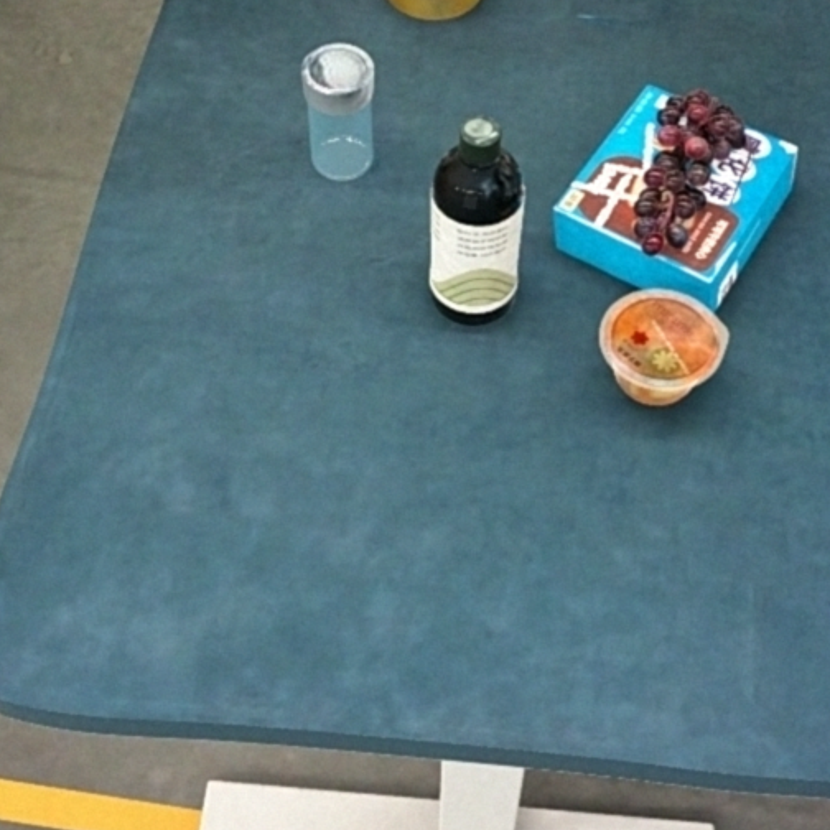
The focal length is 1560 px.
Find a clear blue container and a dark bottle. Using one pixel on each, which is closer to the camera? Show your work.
Clear blue container: at (333, 137), depth ≈ 125.0 cm
Dark bottle: at (478, 228), depth ≈ 111.2 cm
Depths: 111.2 < 125.0
Closer: dark bottle
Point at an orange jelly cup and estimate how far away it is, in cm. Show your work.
Location: (687, 336)
Edge pixels: (619, 382), (699, 302)
Size in the image = sqrt((699 - 619)^2 + (382 - 302)^2) = 113 px
Real size ≈ 8.6 cm
Distance = focal length * real size / size in the image = 1560 * 8.6 / 113 = 118.7 cm
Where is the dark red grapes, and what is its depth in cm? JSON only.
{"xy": [699, 134], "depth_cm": 122.7}
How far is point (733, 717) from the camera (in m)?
1.036
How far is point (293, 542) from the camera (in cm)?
110.1
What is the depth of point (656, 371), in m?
1.125
